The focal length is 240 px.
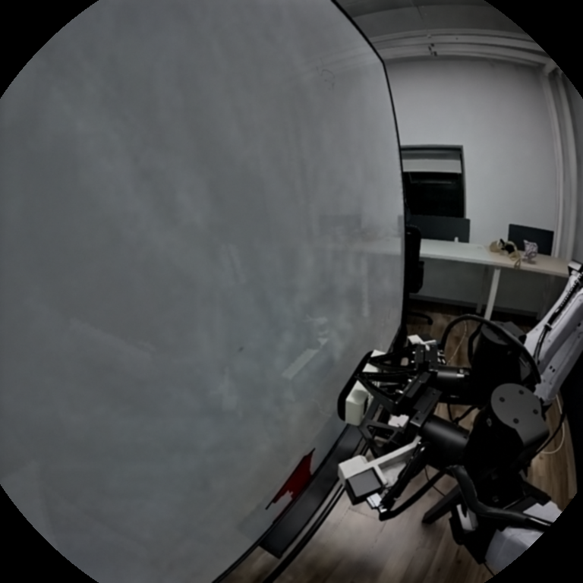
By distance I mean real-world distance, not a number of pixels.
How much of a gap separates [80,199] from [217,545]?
369 mm

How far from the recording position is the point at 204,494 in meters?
0.155

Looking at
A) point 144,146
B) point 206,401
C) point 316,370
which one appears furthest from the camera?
point 316,370

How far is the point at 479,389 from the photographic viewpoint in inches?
9.40

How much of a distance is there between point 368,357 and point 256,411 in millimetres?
203

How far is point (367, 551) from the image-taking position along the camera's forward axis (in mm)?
563

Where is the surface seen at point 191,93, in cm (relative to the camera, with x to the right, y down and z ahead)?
(-6.3, -12.5, 10.7)

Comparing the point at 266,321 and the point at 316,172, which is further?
the point at 316,172

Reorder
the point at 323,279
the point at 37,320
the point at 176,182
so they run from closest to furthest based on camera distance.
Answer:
1. the point at 37,320
2. the point at 176,182
3. the point at 323,279

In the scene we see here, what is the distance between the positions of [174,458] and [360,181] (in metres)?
0.403

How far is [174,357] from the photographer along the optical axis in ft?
0.434

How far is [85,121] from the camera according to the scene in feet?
0.213

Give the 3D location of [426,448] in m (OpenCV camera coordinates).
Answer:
(0.129, 0.150, 0.171)

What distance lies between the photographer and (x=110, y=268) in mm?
96

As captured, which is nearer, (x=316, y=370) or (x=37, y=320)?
(x=37, y=320)

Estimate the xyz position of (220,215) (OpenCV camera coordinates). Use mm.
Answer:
(-46, -50, 148)

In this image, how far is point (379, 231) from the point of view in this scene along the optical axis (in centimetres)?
43.4

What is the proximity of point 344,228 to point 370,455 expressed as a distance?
4.259 ft

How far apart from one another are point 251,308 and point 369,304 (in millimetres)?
304

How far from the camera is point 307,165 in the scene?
0.217m

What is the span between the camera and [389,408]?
0.698 ft

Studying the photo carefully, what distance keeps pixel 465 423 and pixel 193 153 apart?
68.17 inches

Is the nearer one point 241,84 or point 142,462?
point 142,462
